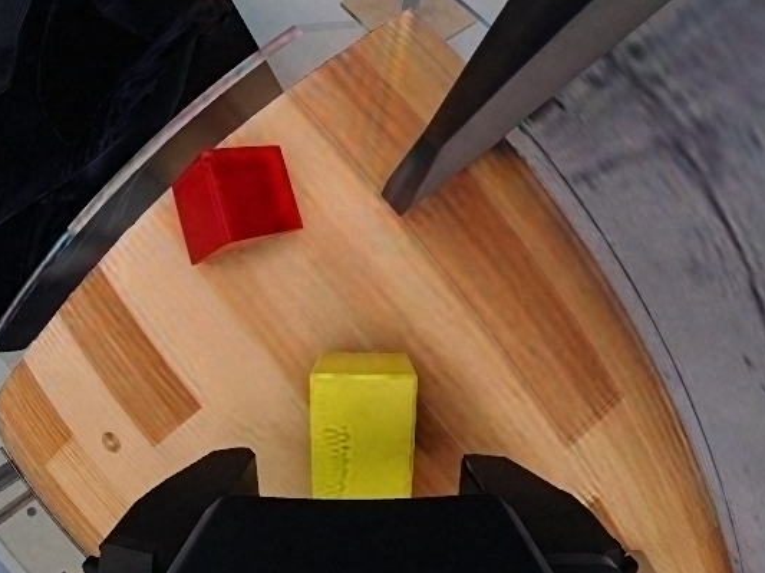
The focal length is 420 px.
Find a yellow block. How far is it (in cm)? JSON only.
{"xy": [352, 389], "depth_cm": 10.4}
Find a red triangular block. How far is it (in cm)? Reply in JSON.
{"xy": [223, 193], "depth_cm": 11.0}
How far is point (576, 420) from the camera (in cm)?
13.4
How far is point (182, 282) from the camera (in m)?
0.13
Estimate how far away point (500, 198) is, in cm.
12.9
